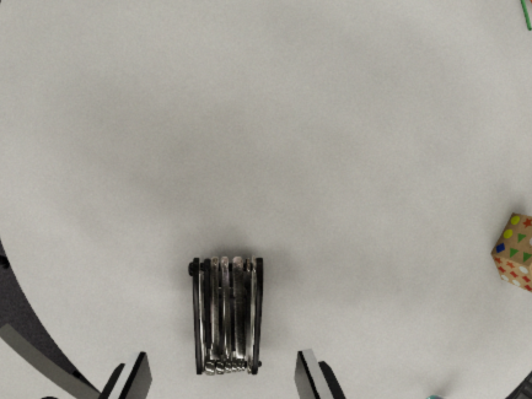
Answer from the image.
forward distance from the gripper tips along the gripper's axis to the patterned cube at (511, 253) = 0.033 m
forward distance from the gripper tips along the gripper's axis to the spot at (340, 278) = 0.058 m
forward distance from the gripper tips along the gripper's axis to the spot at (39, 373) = 0.059 m
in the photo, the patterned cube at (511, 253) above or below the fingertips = above
